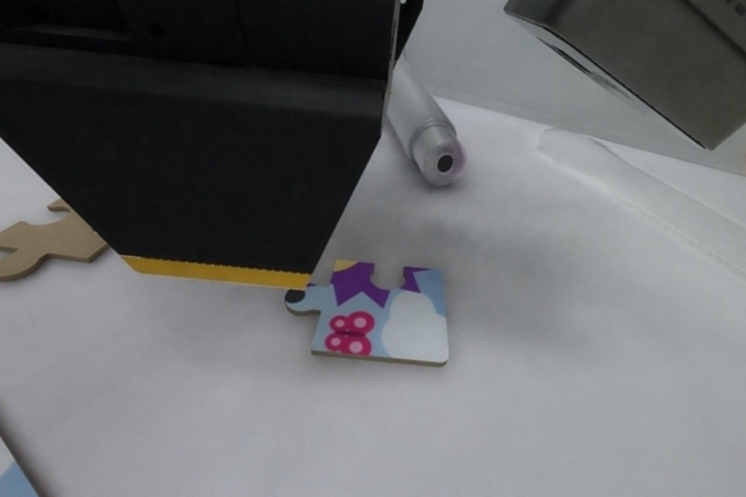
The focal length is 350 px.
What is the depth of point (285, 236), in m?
0.061
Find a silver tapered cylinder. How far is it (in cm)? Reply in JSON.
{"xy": [433, 152], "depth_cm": 18.7}
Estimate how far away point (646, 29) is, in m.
0.052
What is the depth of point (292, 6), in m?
0.045
